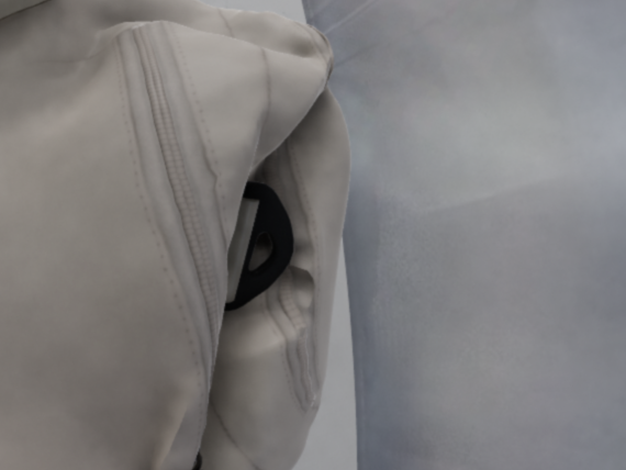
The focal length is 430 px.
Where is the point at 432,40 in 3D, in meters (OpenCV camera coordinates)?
(0.114, -0.169, 0.352)

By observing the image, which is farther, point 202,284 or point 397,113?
point 397,113

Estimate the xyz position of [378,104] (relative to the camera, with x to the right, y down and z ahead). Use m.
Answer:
(0.067, -0.125, 0.409)

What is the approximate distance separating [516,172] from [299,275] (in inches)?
8.98

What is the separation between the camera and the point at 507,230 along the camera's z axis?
31.7 cm

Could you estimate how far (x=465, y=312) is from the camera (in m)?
0.350

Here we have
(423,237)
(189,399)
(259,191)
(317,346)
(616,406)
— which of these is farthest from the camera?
(423,237)

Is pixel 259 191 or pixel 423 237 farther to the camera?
pixel 423 237

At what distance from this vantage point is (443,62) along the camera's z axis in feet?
1.144

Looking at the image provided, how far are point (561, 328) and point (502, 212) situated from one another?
0.329 ft

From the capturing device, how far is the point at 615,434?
0.804 ft

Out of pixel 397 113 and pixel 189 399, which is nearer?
pixel 189 399

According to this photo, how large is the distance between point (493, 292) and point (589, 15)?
22.3 cm

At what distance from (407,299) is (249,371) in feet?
0.898

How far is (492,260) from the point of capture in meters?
0.329

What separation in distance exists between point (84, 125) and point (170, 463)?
0.106 m

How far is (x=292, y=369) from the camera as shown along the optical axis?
0.154 m

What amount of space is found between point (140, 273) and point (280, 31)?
0.131 m

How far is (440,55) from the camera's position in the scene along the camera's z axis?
0.349 metres

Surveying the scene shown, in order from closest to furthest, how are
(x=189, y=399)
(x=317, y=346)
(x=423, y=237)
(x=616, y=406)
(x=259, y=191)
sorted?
(x=189, y=399)
(x=259, y=191)
(x=317, y=346)
(x=616, y=406)
(x=423, y=237)

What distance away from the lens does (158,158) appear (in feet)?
0.368

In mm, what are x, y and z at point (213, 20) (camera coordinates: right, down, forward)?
(-45, -105, 189)

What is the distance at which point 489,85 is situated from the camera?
0.320 meters
